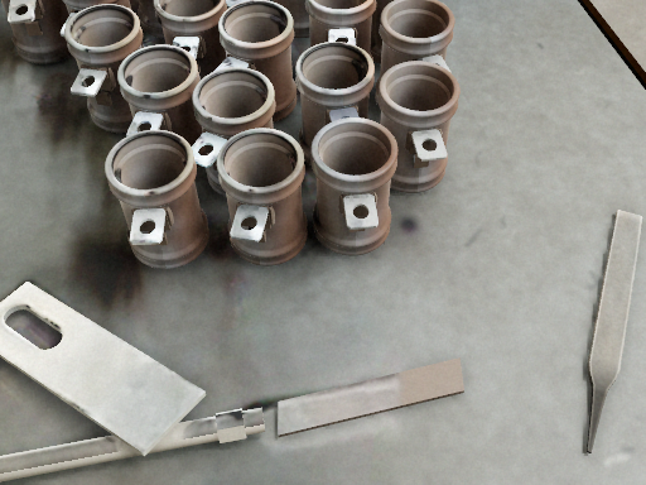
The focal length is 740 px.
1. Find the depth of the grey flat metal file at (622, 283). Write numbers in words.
Five hundred thirteen millimetres.
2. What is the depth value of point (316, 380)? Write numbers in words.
Four hundred seventy-seven millimetres.
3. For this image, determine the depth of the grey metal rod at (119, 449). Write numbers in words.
Four hundred thirty-six millimetres.
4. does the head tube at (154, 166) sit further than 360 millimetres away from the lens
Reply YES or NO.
YES.
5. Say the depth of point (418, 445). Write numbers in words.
Four hundred fifty-one millimetres.
